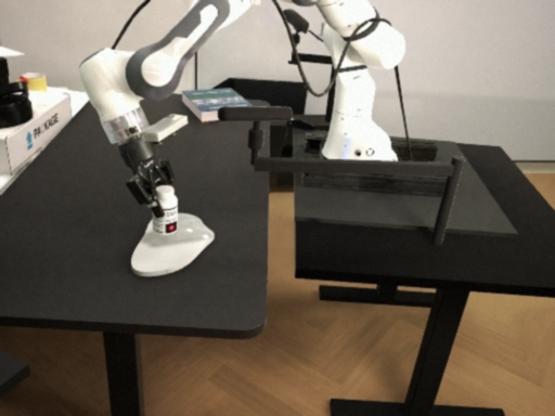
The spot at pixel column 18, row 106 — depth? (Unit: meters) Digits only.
1.58
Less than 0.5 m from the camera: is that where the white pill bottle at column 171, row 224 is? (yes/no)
No.
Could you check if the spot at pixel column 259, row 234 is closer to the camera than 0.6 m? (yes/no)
No.
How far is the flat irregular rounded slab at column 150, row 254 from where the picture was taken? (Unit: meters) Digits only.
1.22
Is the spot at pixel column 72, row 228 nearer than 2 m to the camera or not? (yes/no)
Yes.
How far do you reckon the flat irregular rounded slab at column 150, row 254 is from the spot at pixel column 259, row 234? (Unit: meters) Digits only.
0.28
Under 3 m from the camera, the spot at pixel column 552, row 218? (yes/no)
Yes.
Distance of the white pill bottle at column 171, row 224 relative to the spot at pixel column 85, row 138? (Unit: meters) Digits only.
0.74
